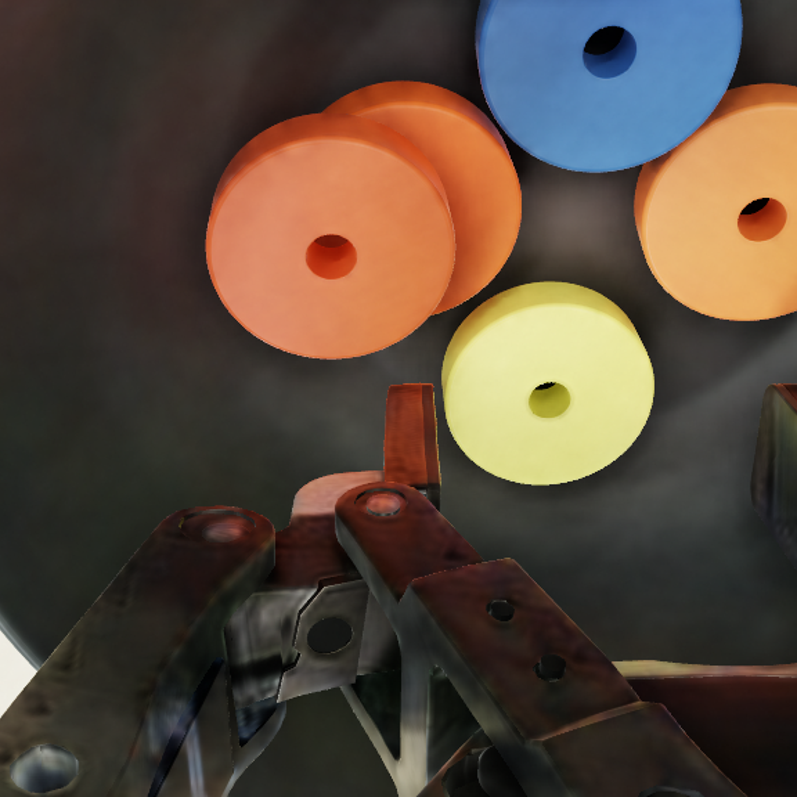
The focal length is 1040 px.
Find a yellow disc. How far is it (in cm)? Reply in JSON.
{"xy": [563, 328], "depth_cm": 16.9}
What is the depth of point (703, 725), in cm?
9.0
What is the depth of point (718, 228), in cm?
15.9
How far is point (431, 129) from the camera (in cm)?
15.0
